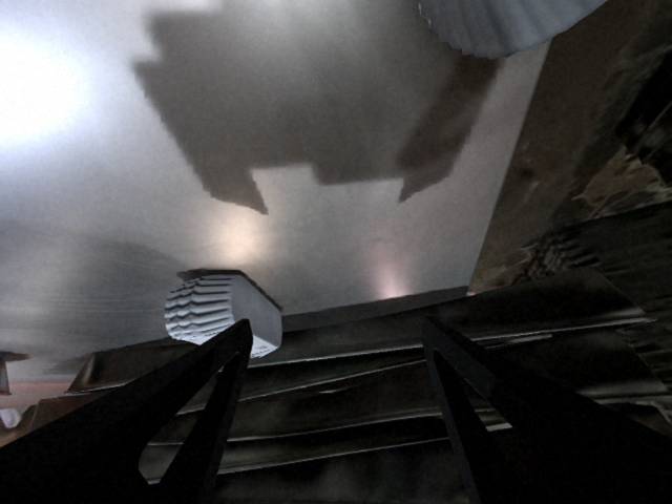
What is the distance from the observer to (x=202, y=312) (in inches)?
7.48

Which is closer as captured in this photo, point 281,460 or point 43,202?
point 43,202

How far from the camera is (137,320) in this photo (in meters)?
0.311

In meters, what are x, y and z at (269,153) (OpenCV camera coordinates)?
(-0.033, -0.048, 0.116)

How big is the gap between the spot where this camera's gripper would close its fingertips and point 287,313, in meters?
0.248

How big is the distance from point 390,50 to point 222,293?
0.195 m

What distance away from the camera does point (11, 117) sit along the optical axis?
9.2 centimetres

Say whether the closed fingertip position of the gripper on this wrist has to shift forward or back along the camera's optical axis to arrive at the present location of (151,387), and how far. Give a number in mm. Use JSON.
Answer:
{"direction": "back", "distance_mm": 53}

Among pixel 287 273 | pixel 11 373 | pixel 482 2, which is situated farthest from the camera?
pixel 11 373

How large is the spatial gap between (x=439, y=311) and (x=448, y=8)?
29.6 centimetres

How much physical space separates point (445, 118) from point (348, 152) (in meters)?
0.047

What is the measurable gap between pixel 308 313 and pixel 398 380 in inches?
5.89

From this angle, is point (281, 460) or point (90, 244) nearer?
point (90, 244)

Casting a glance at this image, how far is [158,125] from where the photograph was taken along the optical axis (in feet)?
0.328

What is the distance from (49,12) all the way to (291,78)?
0.070 metres

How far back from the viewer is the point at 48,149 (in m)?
0.104

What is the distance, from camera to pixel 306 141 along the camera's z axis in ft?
0.369

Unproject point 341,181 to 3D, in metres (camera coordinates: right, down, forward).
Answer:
(0.003, -0.041, 0.136)

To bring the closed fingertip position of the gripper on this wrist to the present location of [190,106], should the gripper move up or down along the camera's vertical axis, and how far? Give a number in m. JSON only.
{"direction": "up", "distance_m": 0.094}

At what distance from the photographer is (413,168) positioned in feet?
0.435

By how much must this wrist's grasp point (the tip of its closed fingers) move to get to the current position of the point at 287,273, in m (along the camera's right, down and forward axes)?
(-0.048, -0.015, 0.120)

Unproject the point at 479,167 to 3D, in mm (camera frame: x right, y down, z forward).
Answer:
(83, -49, 137)

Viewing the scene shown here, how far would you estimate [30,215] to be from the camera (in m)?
0.137

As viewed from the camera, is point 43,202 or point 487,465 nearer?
point 487,465

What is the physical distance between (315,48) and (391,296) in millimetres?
285

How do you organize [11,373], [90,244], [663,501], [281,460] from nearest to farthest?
1. [663,501]
2. [90,244]
3. [281,460]
4. [11,373]

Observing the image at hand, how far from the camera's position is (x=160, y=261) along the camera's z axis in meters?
0.192
